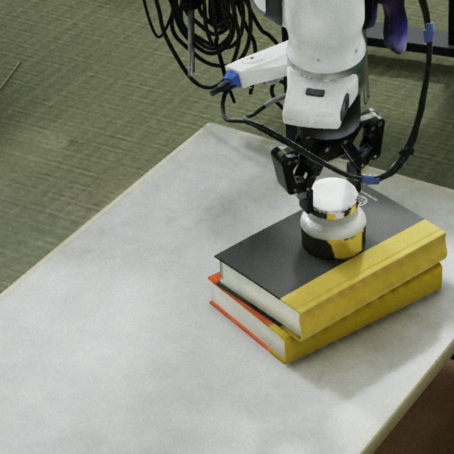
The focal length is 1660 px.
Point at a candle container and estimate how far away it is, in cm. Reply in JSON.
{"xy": [336, 233], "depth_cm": 198.5}
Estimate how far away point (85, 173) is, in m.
3.201
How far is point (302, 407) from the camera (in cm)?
191.8
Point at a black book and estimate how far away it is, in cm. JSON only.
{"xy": [292, 295], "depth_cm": 195.2}
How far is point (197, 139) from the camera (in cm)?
242.7
